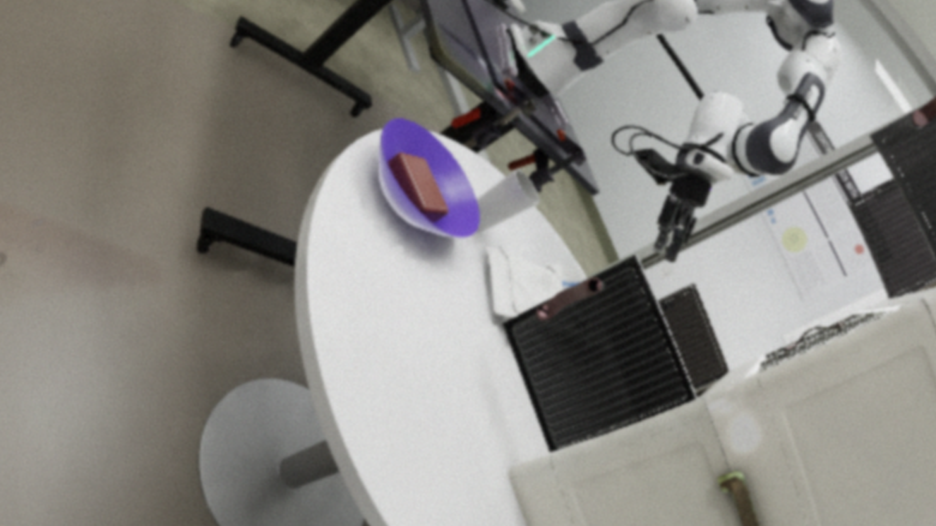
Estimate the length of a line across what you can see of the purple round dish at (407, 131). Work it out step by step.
Actual span ~ 18.9 cm
Edges: (380, 139), (474, 232)
Span in pixels = sqrt((474 - 380)**2 + (232 - 139)**2) = 132 px
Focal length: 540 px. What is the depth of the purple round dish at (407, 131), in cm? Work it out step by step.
Depth = focal length * actual span / span in pixels = 540 * 18.9 / 132 = 77.3 cm
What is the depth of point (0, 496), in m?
0.684
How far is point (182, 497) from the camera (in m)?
1.002
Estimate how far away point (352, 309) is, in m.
0.572
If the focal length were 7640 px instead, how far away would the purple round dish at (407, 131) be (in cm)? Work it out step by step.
Depth = focal length * actual span / span in pixels = 7640 * 18.9 / 132 = 1093.9 cm
